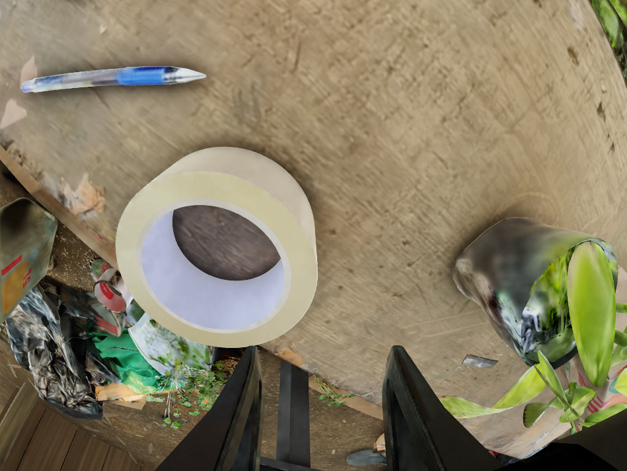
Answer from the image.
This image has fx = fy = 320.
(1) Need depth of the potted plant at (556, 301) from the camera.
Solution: It's about 129 mm away.
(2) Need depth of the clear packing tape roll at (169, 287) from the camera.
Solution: It's about 172 mm away.
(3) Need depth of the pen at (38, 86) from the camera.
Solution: It's about 129 mm away.
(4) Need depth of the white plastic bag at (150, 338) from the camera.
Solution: It's about 518 mm away.
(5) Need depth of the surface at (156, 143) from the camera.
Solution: It's about 165 mm away.
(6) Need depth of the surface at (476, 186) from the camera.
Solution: It's about 184 mm away.
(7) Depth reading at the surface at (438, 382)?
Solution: It's 281 mm away.
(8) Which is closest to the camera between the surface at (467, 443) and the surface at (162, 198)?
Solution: Pretty sure it's the surface at (467, 443).
